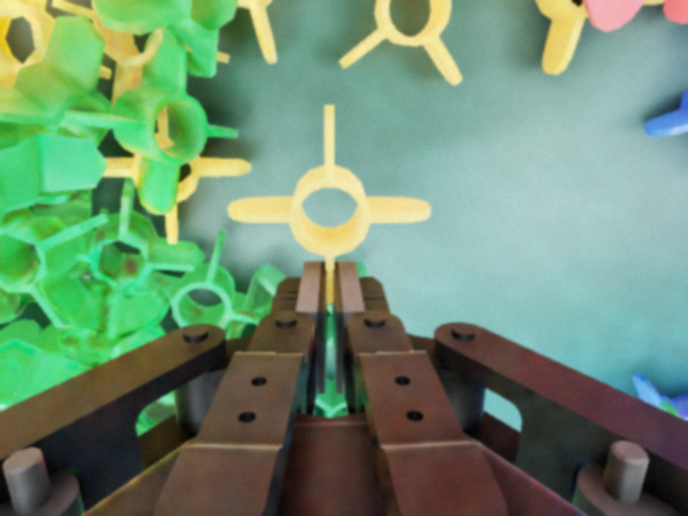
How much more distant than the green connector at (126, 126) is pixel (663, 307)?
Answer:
80 mm
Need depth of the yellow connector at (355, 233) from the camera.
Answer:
145 mm
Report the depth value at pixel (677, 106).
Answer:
197 mm
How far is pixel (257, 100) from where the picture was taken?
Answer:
189 mm
